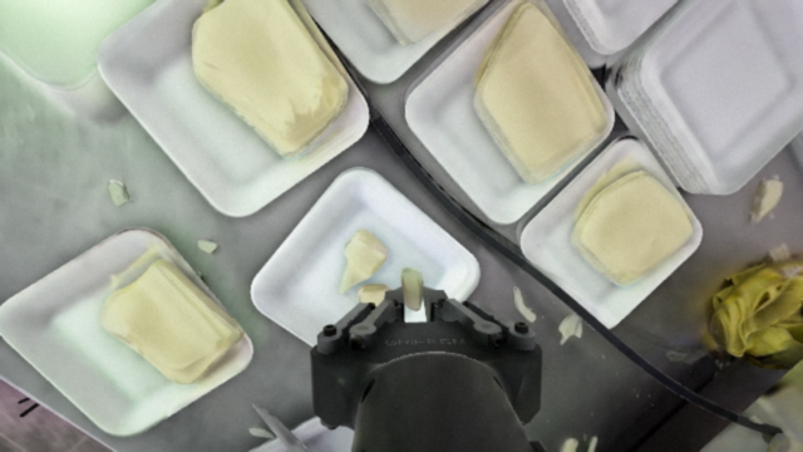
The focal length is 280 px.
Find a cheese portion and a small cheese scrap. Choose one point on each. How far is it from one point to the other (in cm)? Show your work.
Cheese portion: pixel (196, 334), depth: about 22.7 cm
Small cheese scrap: pixel (415, 284), depth: about 22.5 cm
Offset in the image plane: about 18.0 cm
Depth offset = 22.7 - 22.5 = 0.2 cm
Distance = sqrt(offset in the image plane^2 + depth offset^2) = sqrt(18.0^2 + 0.2^2) = 18.0 cm
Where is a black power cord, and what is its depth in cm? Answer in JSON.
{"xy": [425, 180], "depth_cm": 24.5}
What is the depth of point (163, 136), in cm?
20.9
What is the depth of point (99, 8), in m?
0.204
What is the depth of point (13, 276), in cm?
22.7
